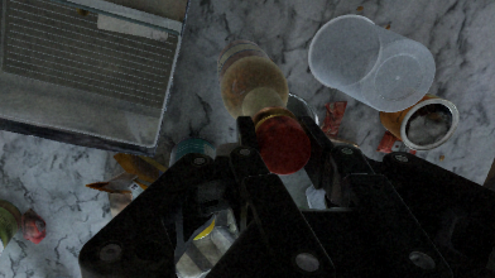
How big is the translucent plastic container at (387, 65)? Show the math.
Real size ≈ 16.6 cm
Opposite edges: (314, 37), (427, 89)
Size in the image = sqrt((427 - 314)^2 + (89 - 37)^2) = 124 px
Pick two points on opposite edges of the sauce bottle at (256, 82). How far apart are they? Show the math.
Real size ≈ 4.4 cm
Opposite edges: (221, 93), (284, 75)
Size in the image = sqrt((284 - 221)^2 + (93 - 75)^2) = 66 px
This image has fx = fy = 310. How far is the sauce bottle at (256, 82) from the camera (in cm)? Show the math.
Distance = focal length * real size / size in the image = 310 * 4.4 / 66 = 20.7 cm
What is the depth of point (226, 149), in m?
0.135
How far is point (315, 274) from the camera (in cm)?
6.5
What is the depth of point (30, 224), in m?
0.559
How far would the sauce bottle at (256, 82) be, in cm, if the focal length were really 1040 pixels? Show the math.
Distance = focal length * real size / size in the image = 1040 * 4.4 / 66 = 69.3 cm
